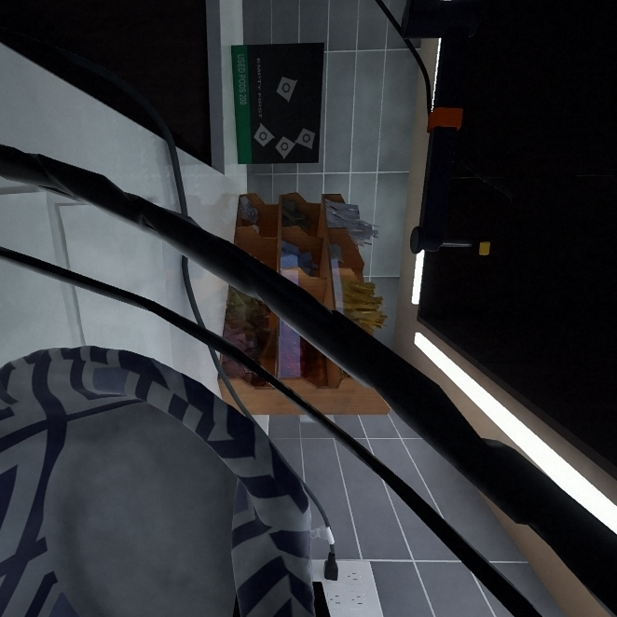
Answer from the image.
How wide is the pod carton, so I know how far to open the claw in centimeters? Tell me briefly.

Looks like 25.3cm.

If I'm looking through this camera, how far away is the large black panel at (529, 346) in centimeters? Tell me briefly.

Close to 98.8cm.

